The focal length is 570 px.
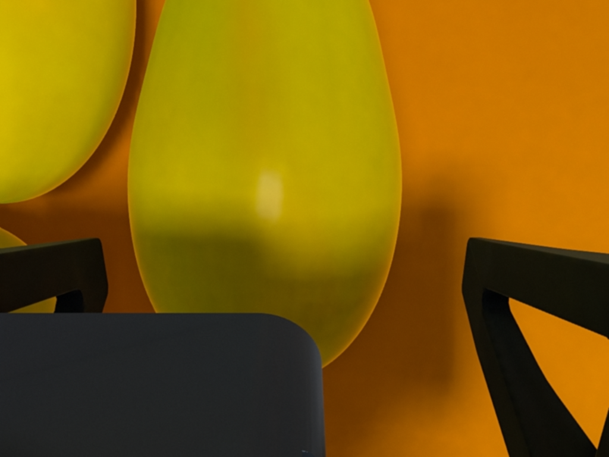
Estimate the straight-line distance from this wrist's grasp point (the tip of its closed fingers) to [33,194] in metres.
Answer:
0.06

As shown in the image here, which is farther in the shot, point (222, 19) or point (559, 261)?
point (222, 19)

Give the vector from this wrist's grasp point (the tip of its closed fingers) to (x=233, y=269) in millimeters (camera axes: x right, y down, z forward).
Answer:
(-9, 0, -22)

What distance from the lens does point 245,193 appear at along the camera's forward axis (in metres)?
0.11

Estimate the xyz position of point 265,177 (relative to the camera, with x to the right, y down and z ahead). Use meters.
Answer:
(-0.007, -0.010, 0.108)

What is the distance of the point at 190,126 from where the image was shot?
111mm

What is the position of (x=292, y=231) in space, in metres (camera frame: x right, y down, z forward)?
(-0.002, 0.001, 0.110)

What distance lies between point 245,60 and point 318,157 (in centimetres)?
2.3

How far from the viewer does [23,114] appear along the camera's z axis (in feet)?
0.37

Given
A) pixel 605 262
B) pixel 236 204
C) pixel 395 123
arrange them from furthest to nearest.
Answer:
pixel 395 123 → pixel 236 204 → pixel 605 262

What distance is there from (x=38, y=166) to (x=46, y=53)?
0.085 ft

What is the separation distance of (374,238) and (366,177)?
0.044 ft

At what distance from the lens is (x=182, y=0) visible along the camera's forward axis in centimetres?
11.8

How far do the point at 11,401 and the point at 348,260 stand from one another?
0.08m

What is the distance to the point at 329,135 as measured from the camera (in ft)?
0.36

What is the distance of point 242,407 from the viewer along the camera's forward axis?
40 millimetres

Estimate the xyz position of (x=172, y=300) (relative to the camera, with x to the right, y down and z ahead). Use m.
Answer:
(-0.028, 0.015, 0.121)

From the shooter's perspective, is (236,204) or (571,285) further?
(236,204)

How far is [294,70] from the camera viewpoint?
0.11 metres

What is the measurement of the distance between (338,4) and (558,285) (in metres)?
0.07

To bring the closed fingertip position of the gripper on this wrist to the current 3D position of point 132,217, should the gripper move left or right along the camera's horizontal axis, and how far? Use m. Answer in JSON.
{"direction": "left", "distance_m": 0.034}

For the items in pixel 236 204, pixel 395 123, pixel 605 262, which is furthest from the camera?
pixel 395 123

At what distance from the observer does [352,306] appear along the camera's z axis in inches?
4.85

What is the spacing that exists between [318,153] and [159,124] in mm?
33

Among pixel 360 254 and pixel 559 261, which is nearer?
pixel 559 261

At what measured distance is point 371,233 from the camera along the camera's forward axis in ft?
0.39
